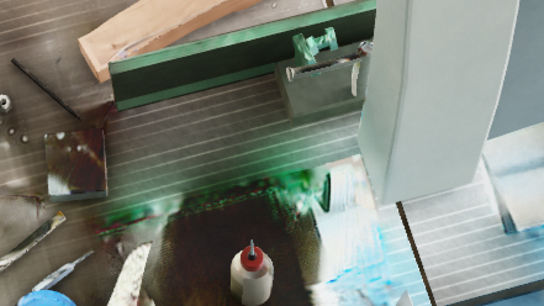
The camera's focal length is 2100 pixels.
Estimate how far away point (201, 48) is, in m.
2.164
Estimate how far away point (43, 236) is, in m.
2.188
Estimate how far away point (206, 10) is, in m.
2.241
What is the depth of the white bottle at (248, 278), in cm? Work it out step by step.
Actual size ≈ 4.2 cm
Endpoints: (230, 278), (272, 280)
Size in pixels = √((272 - 230)² + (280 - 278)²) = 42 px
Distance from the camera = focal length · actual size / size in pixels = 2100 · 4.2 / 42 = 210.0 cm
